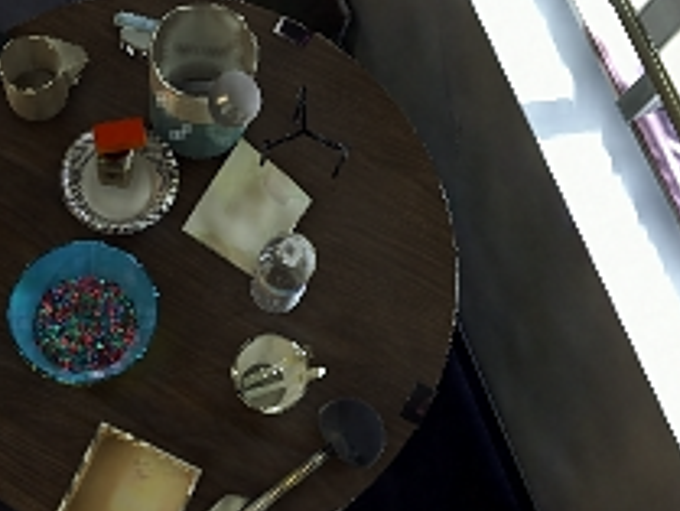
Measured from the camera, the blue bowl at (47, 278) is 1.32 metres away.
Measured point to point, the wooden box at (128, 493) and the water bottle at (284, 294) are 0.30 metres apart.
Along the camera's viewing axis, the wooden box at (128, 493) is 1.33 metres out.
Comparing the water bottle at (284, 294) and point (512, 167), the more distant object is point (512, 167).
